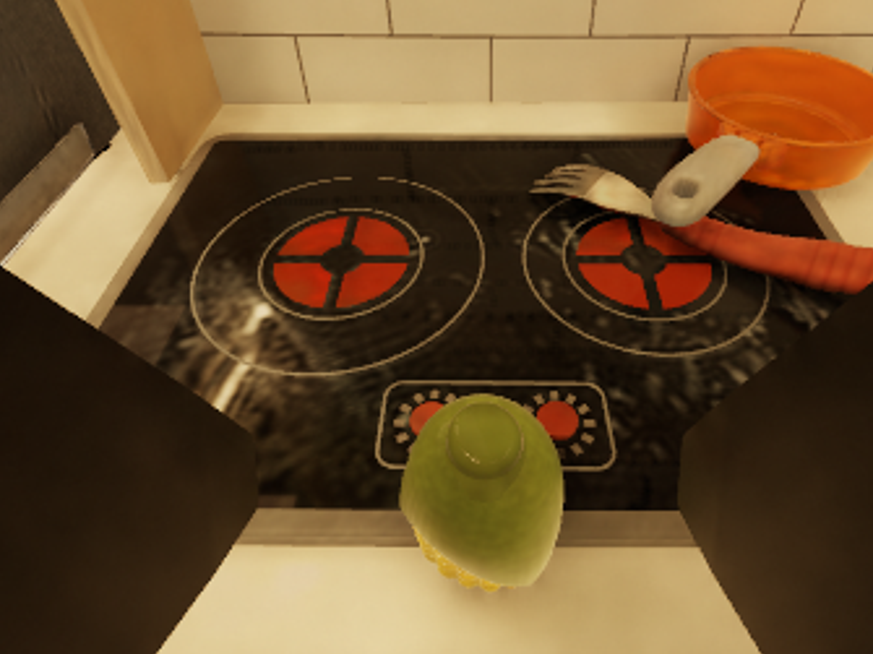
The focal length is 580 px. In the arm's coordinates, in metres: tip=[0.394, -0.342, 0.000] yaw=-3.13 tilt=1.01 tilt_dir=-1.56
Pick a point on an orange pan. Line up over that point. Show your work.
Orange pan: pixel (822, 121)
Going straight down, the gripper lands at: (477, 616)
Gap right in the image ≈ 0.166 m
Gap up in the image ≈ 0.214 m
Image right, in the arm's axes = (cos(yaw), sin(yaw)) = (cos(-3.13), sin(-3.13)) = (-1.000, -0.012)
Image up, in the arm's axes = (-sin(yaw), cos(yaw)) = (0.012, -1.000)
Move = gap right * image right + gap up * image up = 0.166 * (-1.000, -0.012) + 0.214 * (0.012, -1.000) = (-0.163, -0.216) m
Goal = tip + move = (0.394, -0.342) + (-0.163, -0.216) = (0.231, -0.558) m
Length of the move = sqrt((-0.163)^2 + (-0.216)^2) = 0.271 m
Lined up before the move (within 0.02 m)? 0.271 >= 0.02, so no
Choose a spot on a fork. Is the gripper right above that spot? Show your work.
Fork: pixel (816, 256)
Going straight down, the gripper lands at: (477, 616)
Gap right in the image ≈ 0.113 m
Gap up in the image ≈ 0.102 m
Image right, in the arm's axes = (cos(yaw), sin(yaw)) = (cos(-3.13), sin(-3.13)) = (-1.000, -0.012)
Image up, in the arm's axes = (-sin(yaw), cos(yaw)) = (0.012, -1.000)
Move = gap right * image right + gap up * image up = 0.113 * (-1.000, -0.012) + 0.102 * (0.012, -1.000) = (-0.112, -0.103) m
Goal = tip + move = (0.394, -0.342) + (-0.112, -0.103) = (0.282, -0.445) m
Length of the move = sqrt((-0.112)^2 + (-0.103)^2) = 0.152 m
Lined up (within 0.02 m)? 0.152 >= 0.02, so no
